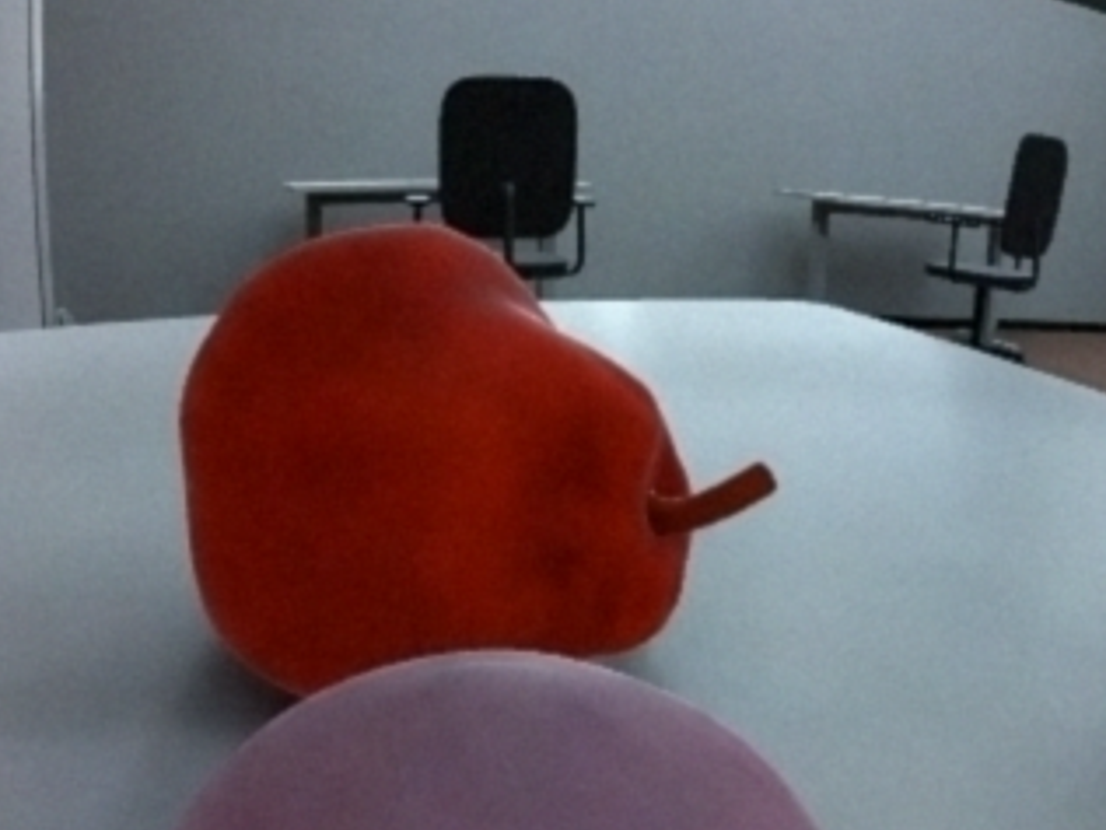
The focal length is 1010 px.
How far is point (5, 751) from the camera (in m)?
0.144
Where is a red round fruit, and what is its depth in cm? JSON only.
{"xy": [320, 390], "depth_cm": 13.5}
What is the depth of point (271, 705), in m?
0.160
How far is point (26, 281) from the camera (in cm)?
102.9
